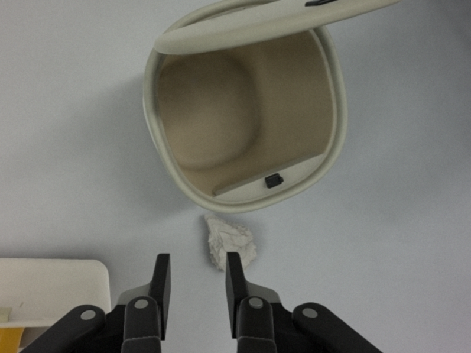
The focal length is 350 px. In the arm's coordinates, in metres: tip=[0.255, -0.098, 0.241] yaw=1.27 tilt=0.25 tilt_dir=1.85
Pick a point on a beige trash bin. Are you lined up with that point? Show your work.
Beige trash bin: pixel (232, 73)
Spot straight below the gripper: (157, 192)
Offset right in the picture ≈ 0.078 m
Offset up in the picture ≈ 0.120 m
Picture right, in the arm's axes = (cos(yaw), sin(yaw)) = (cos(1.27), sin(1.27)) = (0.296, 0.955)
Picture up, in the arm's axes = (-sin(yaw), cos(yaw)) = (-0.955, 0.296)
Move = offset right × picture right + offset up × picture up = 0.078 × (0.296, 0.955) + 0.120 × (-0.955, 0.296) = (-0.092, 0.110) m
Target = tip + move = (0.255, -0.098) + (-0.092, 0.110) = (0.163, 0.012) m
Length of the move = √((-0.092)² + 0.110²) = 0.143 m
Lined up (within 0.02 m)? 0.143 ≥ 0.02, so no
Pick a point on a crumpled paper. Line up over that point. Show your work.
Crumpled paper: pixel (229, 240)
Spot straight below the gripper: (157, 192)
Offset right in the picture ≈ 0.069 m
Offset up in the picture ≈ -0.047 m
Picture right, in the arm's axes = (cos(yaw), sin(yaw)) = (cos(1.27), sin(1.27)) = (0.296, 0.955)
Picture up, in the arm's axes = (-sin(yaw), cos(yaw)) = (-0.955, 0.296)
Move = offset right × picture right + offset up × picture up = 0.069 × (0.296, 0.955) + (-0.047) × (-0.955, 0.296) = (0.065, 0.052) m
Target = tip + move = (0.255, -0.098) + (0.065, 0.052) = (0.320, -0.046) m
Length of the move = √(0.065² + 0.052²) = 0.083 m
Already lined up (within 0.02 m)? 0.083 ≥ 0.02, so no
